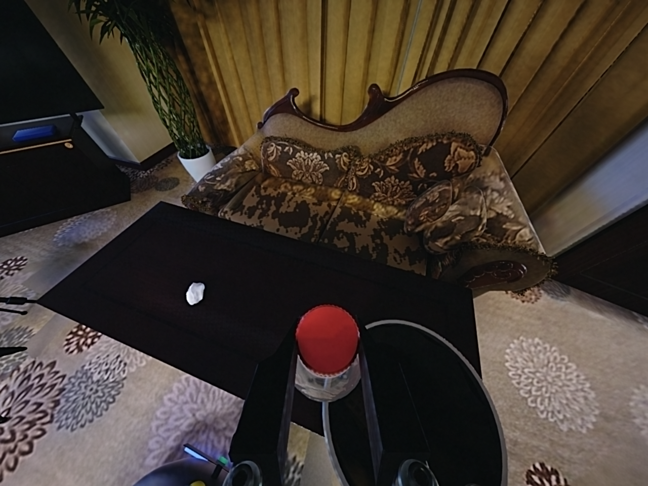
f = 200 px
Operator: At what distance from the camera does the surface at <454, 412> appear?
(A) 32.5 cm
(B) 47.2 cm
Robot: (A)
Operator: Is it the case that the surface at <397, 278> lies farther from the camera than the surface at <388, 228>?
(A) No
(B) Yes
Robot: (A)
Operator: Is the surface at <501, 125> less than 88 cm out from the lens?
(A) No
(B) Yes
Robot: (A)
